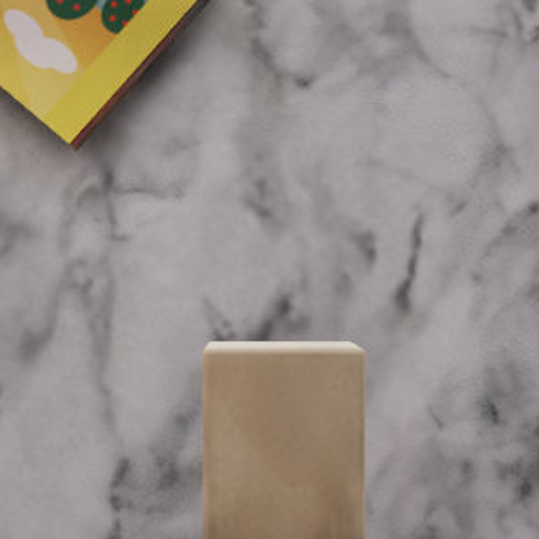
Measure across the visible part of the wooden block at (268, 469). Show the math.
Actual span ≈ 2.4 cm
Edges: (203, 469), (365, 469)
Span in the image = 365 - 203 = 162 px
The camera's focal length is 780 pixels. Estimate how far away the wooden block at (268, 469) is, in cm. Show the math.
Depth = focal length × actual span / span in the image = 780 × 2.4 / 162 = 11.6 cm
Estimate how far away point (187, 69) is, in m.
0.231
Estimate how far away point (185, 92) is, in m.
0.231
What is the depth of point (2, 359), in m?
0.224
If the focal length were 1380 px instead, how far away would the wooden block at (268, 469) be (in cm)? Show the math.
Depth = focal length × actual span / span in the image = 1380 × 2.4 / 162 = 20.4 cm
